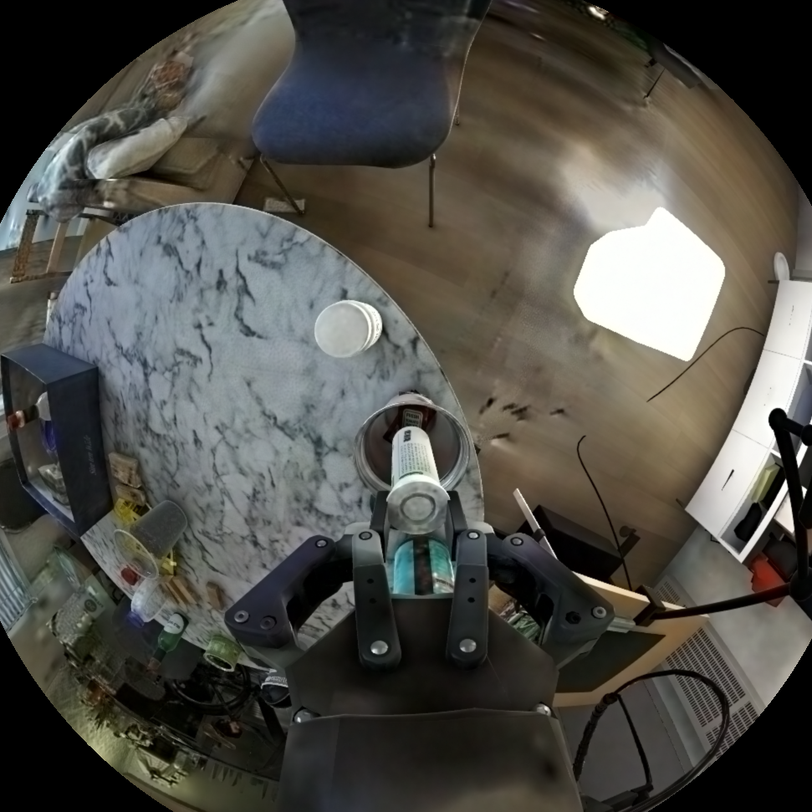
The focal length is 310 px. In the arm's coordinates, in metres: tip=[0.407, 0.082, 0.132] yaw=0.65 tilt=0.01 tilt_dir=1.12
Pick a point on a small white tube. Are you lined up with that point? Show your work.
Small white tube: pixel (412, 439)
Spot straight below the gripper: (415, 451)
Gap right in the picture ≈ -0.002 m
Gap up in the picture ≈ 0.020 m
Picture right, in the arm's axes = (cos(yaw), sin(yaw)) = (cos(0.65), sin(0.65)) = (0.796, 0.605)
Picture up, in the arm's axes = (-sin(yaw), cos(yaw)) = (-0.605, 0.796)
Move = gap right × picture right + gap up × picture up = -0.002 × (0.796, 0.605) + 0.020 × (-0.605, 0.796) = (-0.014, 0.015) m
New position = tip + move = (0.407, 0.082) + (-0.014, 0.015) = (0.393, 0.097) m
Length of the move = √((-0.014)² + 0.015²) = 0.021 m
Lined up (within 0.02 m)? 0.021 ≥ 0.02, so no
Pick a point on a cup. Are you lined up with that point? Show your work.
Cup: pixel (160, 534)
Spot straight below the gripper: (415, 451)
Gap right in the picture ≈ -0.383 m
Gap up in the picture ≈ -0.177 m
Picture right, in the arm's axes = (cos(yaw), sin(yaw)) = (cos(0.65), sin(0.65)) = (0.796, 0.605)
Picture up, in the arm's axes = (-sin(yaw), cos(yaw)) = (-0.605, 0.796)
Move = gap right × picture right + gap up × picture up = -0.383 × (0.796, 0.605) + (-0.177) × (-0.605, 0.796) = (-0.198, -0.373) m
New position = tip + move = (0.407, 0.082) + (-0.198, -0.373) = (0.209, -0.291) m
Length of the move = √((-0.198)² + (-0.373)²) = 0.422 m
Lined up (within 0.02 m)? 0.422 ≥ 0.02, so no
